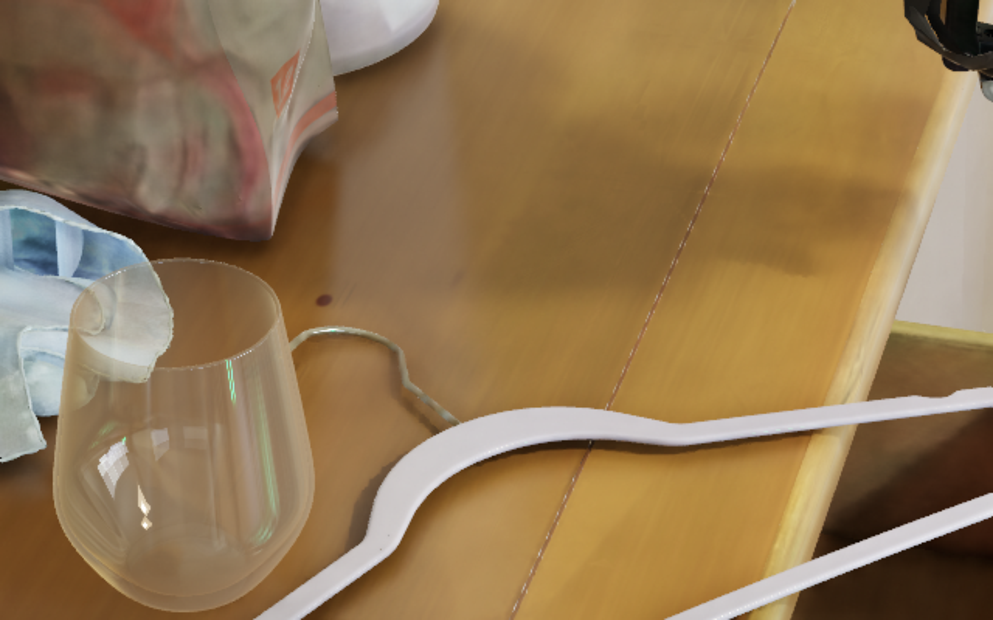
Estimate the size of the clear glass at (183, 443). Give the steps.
Actual size ≈ 12.1 cm
Endpoints: (183, 259), (183, 612)
Apparent size = 612 - 259 = 353 px
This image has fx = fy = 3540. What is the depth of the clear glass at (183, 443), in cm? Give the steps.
Distance = focal length · actual size / apparent size = 3540 · 12.1 / 353 = 121.3 cm
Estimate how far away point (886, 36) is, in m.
1.597
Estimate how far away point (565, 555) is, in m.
1.259
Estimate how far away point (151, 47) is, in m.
1.375
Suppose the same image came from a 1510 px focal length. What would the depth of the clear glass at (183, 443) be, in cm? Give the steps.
Distance = focal length · actual size / apparent size = 1510 · 12.1 / 353 = 51.8 cm
